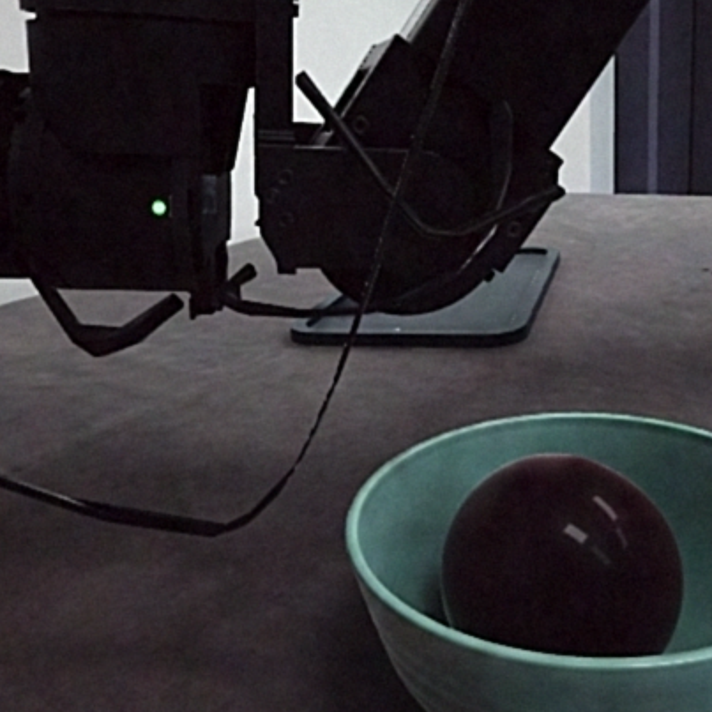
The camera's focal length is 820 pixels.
- Depth estimate for the spot at pixel (x=493, y=546), please. Report lengths in m. A rough figure will do. Just the number.
= 0.20
- how far the spot at pixel (x=244, y=142) from the spot at pixel (x=45, y=387)
Report lengths in m. A rough figure will do. Just the number.
= 0.50
- The spot at pixel (x=204, y=37) nearer to the lens than the spot at pixel (x=612, y=200)?
= yes
- Work out how far the spot at pixel (x=244, y=142) is from the camera's viewpoint. Report lengths in m. A rough figure will do. Just the number.
= 0.95
- The spot at pixel (x=493, y=546) and the spot at pixel (x=204, y=37): distance? Report lengths in m. A rough figure will do. Just the number.
= 0.14
- need distance the spot at pixel (x=707, y=492) to the spot at pixel (x=177, y=483)
Report lengths in m. A rough figure will do. Just the number.
= 0.23
- The spot at pixel (x=45, y=387) or the spot at pixel (x=707, y=492), farther from camera?
= spot at pixel (x=45, y=387)
- I'd like the distance from the camera to the spot at pixel (x=177, y=483). Report lengths in m. A rough figure will do. Just the number.
= 0.38
